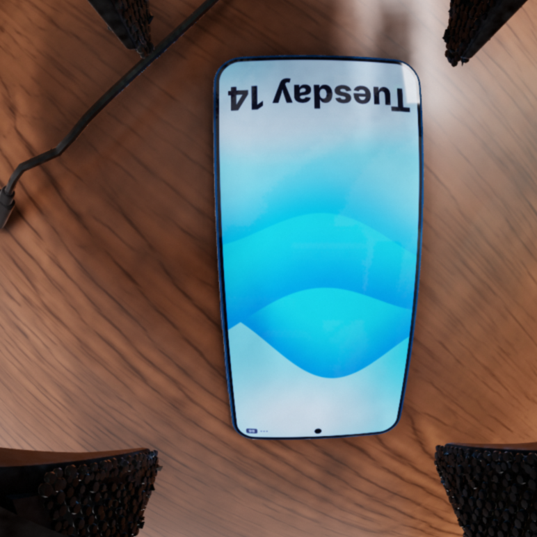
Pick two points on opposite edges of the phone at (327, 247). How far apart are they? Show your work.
Real size ≈ 7.5 cm
Edges: (217, 247), (421, 247)
Size in pixels = 421 − 217 = 204 px
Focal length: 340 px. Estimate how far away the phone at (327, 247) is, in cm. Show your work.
Distance = focal length × real size ÷ size in pixels = 340 × 7.5 ÷ 204 = 12.5 cm
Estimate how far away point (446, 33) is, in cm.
8.9
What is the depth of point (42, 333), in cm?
13.9
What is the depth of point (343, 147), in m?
0.115
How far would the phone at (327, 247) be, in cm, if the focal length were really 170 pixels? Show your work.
Distance = focal length × real size ÷ size in pixels = 170 × 7.5 ÷ 204 = 6.2 cm
